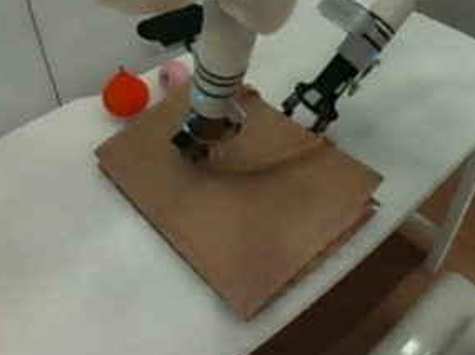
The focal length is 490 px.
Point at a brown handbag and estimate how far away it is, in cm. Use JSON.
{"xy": [284, 214], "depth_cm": 61.9}
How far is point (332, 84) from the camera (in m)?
0.718
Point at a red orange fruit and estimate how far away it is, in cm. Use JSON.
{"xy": [130, 92], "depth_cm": 84.0}
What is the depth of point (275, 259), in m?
0.581
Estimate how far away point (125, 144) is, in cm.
77.0
